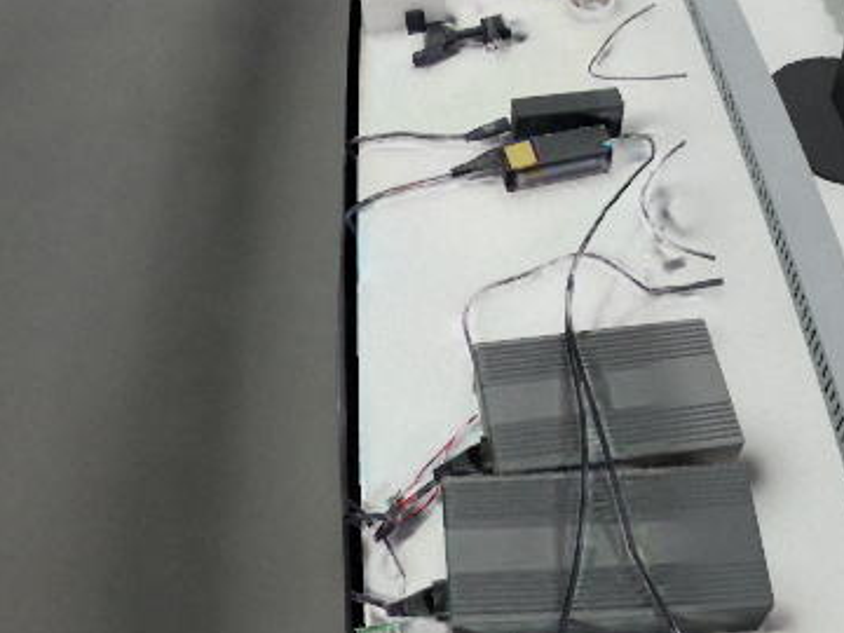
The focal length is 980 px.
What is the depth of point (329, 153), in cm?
99.2
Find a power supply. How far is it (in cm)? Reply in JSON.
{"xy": [643, 427], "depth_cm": 75.2}
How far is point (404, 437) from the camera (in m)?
0.819
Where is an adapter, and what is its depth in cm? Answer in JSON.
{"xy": [561, 109], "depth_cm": 97.1}
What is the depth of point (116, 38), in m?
1.133
